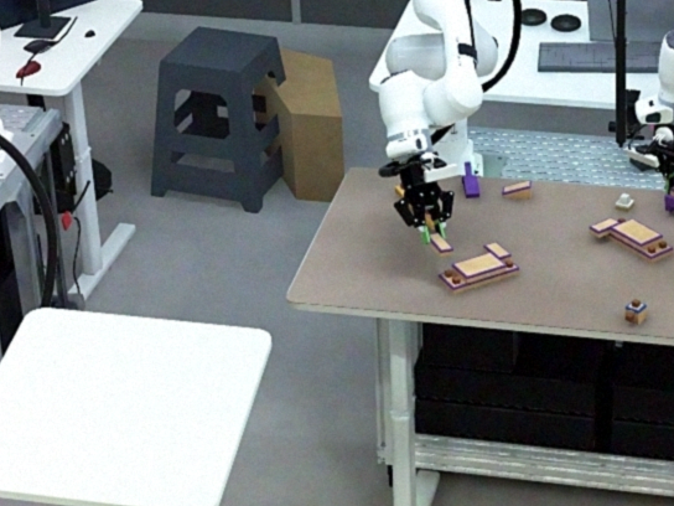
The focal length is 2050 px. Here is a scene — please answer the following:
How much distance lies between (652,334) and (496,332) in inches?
32.53

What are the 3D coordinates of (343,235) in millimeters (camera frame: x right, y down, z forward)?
(15, -39, 4441)

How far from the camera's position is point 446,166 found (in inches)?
164.02

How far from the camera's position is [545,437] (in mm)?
4944

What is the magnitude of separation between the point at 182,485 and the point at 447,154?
1.381 m

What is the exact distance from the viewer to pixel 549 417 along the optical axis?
4912 millimetres

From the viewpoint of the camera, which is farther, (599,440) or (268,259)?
(268,259)

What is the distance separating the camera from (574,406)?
4.879 metres

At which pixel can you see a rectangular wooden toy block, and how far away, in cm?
(473, 268), 423.5 cm

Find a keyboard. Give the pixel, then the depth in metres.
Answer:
[600, 57], 5.208 metres

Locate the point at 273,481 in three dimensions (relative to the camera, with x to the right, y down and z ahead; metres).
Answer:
(-0.160, 0.572, 5.124)

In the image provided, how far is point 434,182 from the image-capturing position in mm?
4269

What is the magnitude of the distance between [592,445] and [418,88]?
1140 millimetres

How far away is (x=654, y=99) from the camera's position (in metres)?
4.083

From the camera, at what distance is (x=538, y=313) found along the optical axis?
4.136 m

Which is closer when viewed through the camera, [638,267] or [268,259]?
[638,267]

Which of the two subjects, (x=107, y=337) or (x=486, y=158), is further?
(x=486, y=158)

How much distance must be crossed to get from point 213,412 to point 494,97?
1.533 metres

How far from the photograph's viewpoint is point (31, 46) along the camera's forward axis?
18.062 ft
